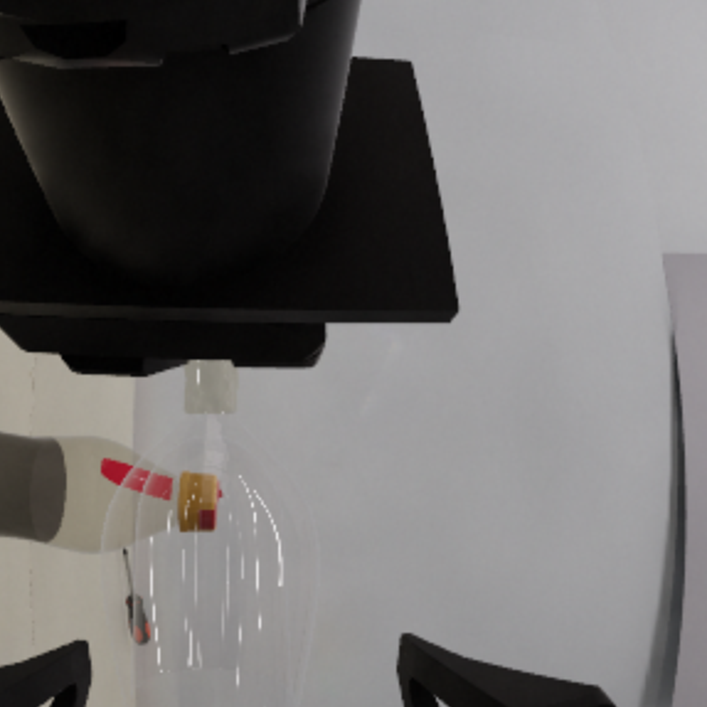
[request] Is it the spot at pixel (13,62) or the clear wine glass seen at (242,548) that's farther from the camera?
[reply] the clear wine glass seen at (242,548)
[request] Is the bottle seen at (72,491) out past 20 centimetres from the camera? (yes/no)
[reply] yes
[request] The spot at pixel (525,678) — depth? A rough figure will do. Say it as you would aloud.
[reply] eleven centimetres
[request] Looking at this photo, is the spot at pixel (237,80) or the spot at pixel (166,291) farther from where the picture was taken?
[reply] the spot at pixel (166,291)
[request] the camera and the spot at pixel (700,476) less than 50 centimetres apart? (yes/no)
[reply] no
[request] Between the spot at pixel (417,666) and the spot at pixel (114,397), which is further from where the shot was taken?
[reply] the spot at pixel (114,397)
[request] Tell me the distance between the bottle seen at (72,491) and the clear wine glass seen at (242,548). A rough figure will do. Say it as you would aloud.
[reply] thirteen centimetres
